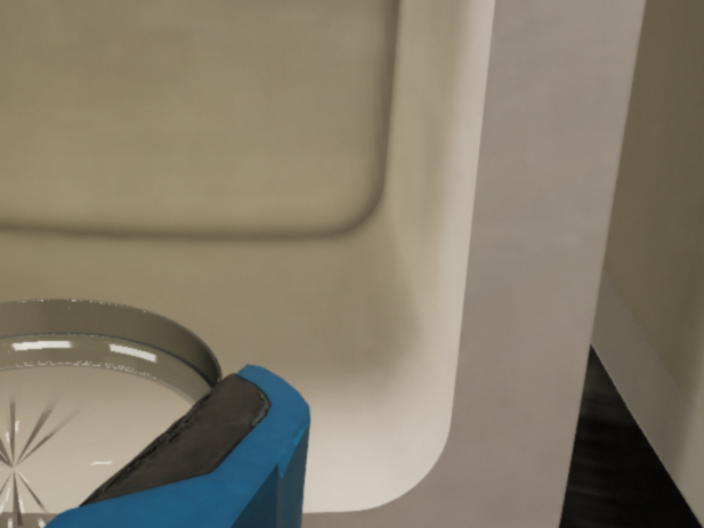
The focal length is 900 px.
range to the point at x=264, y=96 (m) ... 0.364
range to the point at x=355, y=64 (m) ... 0.361
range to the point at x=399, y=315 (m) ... 0.288
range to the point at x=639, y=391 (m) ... 0.251
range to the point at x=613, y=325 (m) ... 0.274
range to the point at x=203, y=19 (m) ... 0.351
